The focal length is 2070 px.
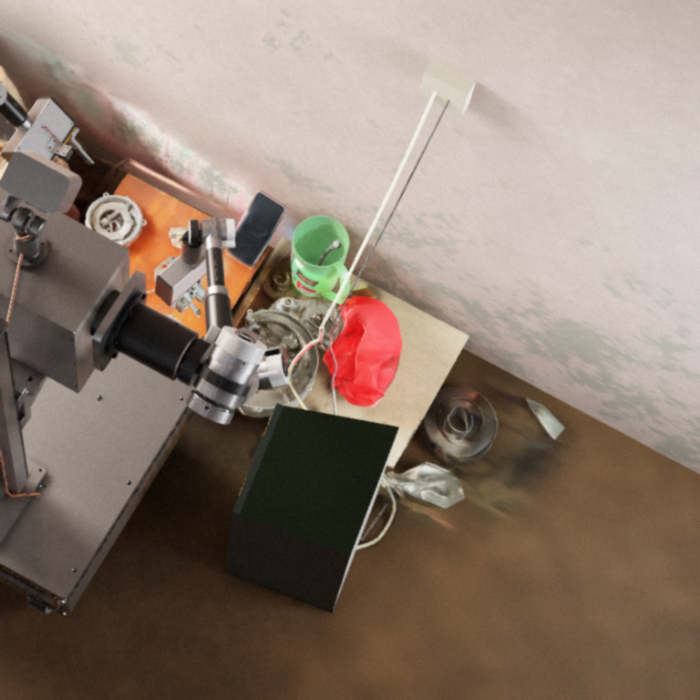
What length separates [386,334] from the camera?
14.650ft

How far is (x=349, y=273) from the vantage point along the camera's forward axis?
4.165 metres

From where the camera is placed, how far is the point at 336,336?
4.540 meters

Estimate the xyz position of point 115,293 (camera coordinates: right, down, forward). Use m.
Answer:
(-0.404, -0.096, 3.563)

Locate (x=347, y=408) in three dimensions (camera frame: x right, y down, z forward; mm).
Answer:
(-5, 128, 4522)

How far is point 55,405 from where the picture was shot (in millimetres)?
4168

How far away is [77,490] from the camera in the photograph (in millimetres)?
4103

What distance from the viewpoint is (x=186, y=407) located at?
13.807ft

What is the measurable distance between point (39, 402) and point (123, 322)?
69.1 cm

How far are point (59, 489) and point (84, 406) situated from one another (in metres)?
0.184

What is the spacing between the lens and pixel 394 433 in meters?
4.174

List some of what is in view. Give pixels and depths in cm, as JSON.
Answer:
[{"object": "grey round clutch cover", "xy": [134, 229], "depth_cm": 455.6}, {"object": "dark gray round hub", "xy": [449, 440], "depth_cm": 456.7}, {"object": "red cloth", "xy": [381, 347], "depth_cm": 444.9}, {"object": "crumpled silver bag", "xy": [446, 493], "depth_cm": 452.0}, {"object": "black speaker", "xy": [303, 490], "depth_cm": 410.9}, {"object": "black smartphone", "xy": [262, 211], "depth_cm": 451.1}]

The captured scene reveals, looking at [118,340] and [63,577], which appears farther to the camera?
[63,577]

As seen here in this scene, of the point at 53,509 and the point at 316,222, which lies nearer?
the point at 53,509

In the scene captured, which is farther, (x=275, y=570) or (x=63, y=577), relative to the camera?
(x=275, y=570)

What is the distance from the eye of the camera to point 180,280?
4.238 m

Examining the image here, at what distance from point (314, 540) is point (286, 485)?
12.7cm

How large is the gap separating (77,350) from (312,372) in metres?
1.044
